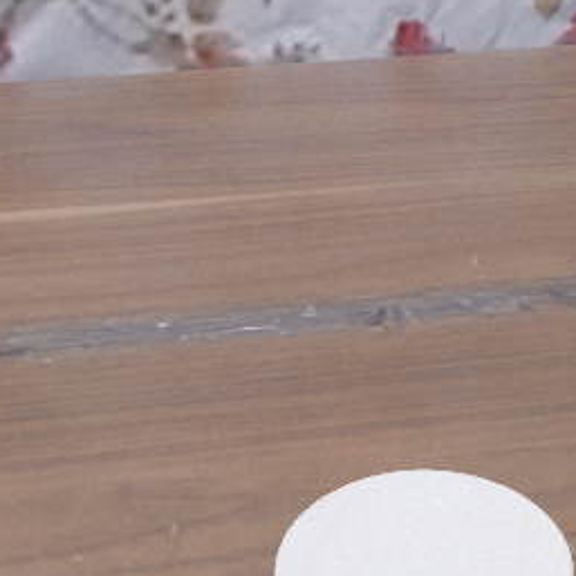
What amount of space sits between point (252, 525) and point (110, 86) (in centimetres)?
35.4

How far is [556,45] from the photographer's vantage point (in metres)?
0.619

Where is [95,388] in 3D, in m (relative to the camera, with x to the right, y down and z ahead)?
(-0.054, 0.029, 0.337)

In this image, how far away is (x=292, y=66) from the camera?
59.8cm

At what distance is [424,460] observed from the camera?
296 millimetres

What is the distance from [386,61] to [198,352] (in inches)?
11.46

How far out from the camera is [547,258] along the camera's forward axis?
0.389 m

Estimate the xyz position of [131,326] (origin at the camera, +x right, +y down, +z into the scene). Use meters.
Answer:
(-0.049, 0.012, 0.368)

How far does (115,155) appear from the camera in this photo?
1.639 feet

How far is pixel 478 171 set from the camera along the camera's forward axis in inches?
18.11

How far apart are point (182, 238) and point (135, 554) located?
0.555ft

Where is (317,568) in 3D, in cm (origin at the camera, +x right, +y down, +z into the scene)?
(0.4, 3.4, 14.4)

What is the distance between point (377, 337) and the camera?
35.1cm

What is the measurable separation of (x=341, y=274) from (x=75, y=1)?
0.282 m

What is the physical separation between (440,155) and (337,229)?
0.262 feet

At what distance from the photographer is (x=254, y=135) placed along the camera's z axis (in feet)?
1.678

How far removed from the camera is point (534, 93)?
1.771 ft
